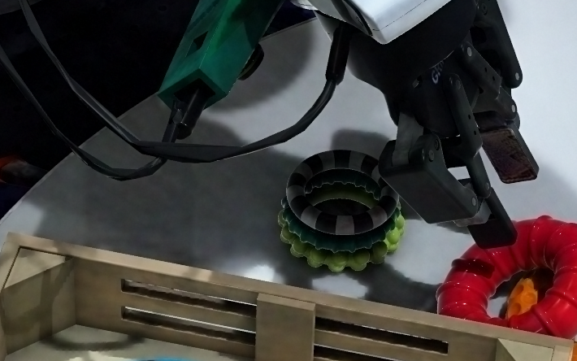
(1) Camera distance of the spot at pixel 373,290?
A. 176 centimeters
B. 113 centimeters
Solution: A
(2) Would the spot at pixel 200,329 be more than 240 centimeters from the camera in this shot?
A. No
B. Yes
Solution: A
(3) The spot at pixel 15,184 is how far from the camera?
A. 50 centimeters
B. 97 centimeters
C. 190 centimeters
D. 26 centimeters
Solution: C
(4) distance camera the spot at pixel 357,253
A. 313 centimeters
B. 176 centimeters
Solution: B
(5) What's the range from the camera to the spot at pixel 268,89?
A. 187 centimeters
B. 122 centimeters
Solution: A
